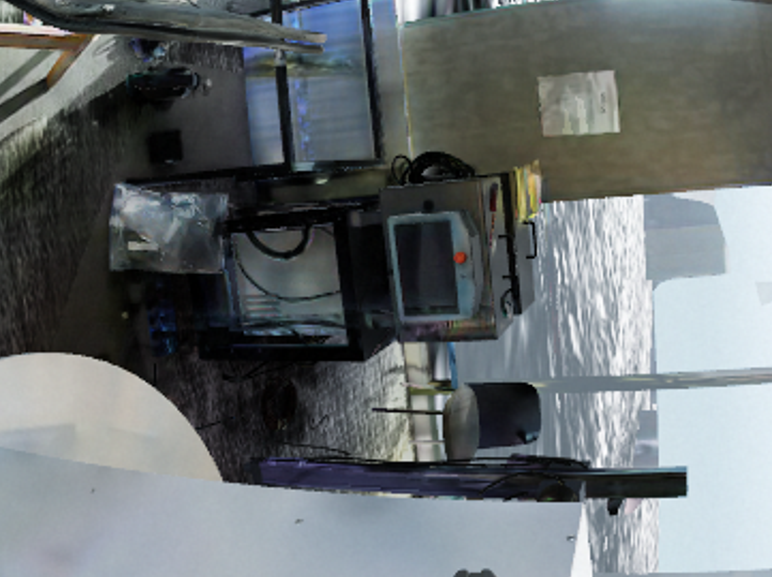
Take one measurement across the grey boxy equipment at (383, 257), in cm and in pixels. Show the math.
Actual span ≈ 115.5 cm
Edges: (190, 291), (536, 231)
Span in the image = √((536 - 190)² + (291 - 231)²) = 351 px
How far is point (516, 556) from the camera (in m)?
0.473
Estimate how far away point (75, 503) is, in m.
0.597
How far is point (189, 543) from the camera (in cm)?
53.1
